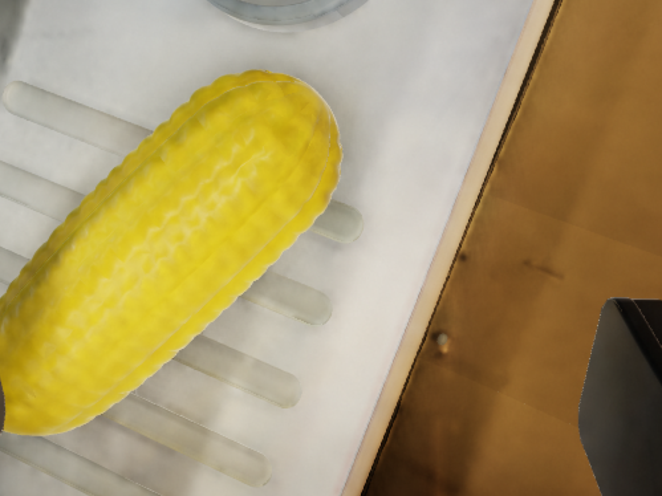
How far is pixel column 32, row 344 from where the picture was taken? Reply in plain English.
=> Pixel column 32, row 344 lies at roughly 141 millimetres from the camera.
I'm checking: the yellow corn @ column 197, row 195 further than 200 millimetres from the camera?
=> no
How far would I have to move to get from the yellow corn @ column 197, row 195 to pixel column 185, row 120 in a straight line? Reply in plain English.
=> The distance from the yellow corn @ column 197, row 195 to pixel column 185, row 120 is 15 millimetres.
